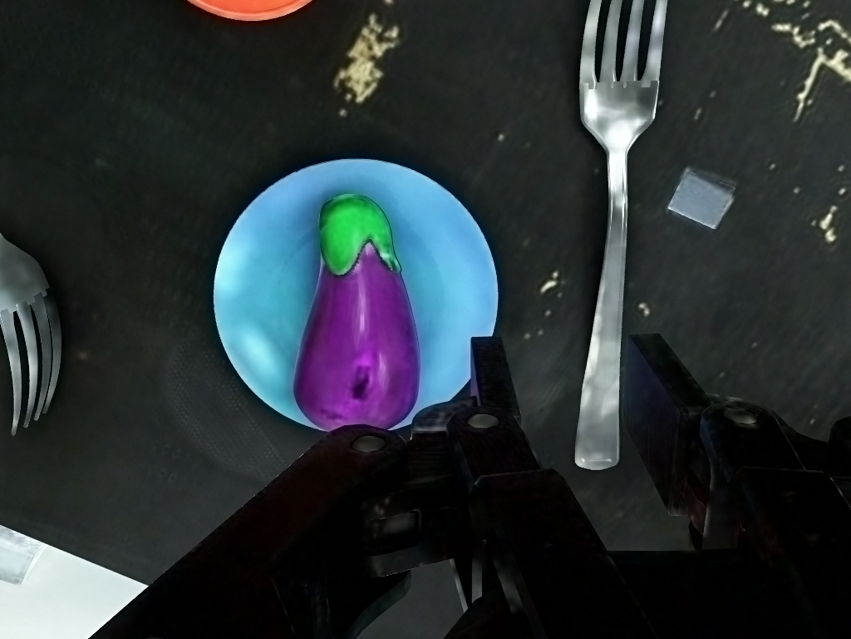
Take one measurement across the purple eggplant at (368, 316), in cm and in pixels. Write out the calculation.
Real span ≈ 3.4 cm
Opposite edges: (311, 307), (415, 324)
Apparent span = √((415 - 311)² + (324 - 307)²) = 105 px
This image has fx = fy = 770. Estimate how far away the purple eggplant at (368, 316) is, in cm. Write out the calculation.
Depth = focal length × real span / apparent span = 770 × 3.4 / 105 = 24.9 cm
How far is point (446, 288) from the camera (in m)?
0.263
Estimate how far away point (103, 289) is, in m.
0.273
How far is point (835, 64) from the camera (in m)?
0.250
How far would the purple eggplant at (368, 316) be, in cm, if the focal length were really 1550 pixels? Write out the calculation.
Depth = focal length × real span / apparent span = 1550 × 3.4 / 105 = 50.2 cm
